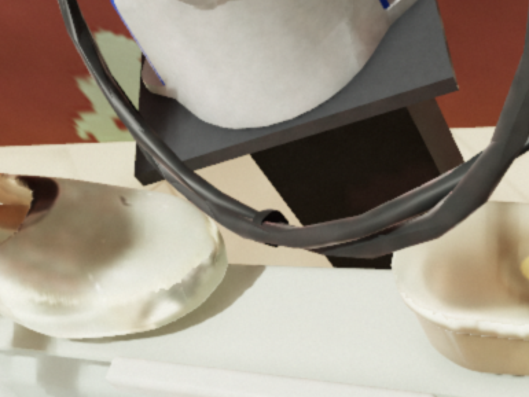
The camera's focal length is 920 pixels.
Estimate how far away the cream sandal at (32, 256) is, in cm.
53.6
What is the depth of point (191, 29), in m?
0.51
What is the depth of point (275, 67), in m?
0.52
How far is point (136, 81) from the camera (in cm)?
184.6
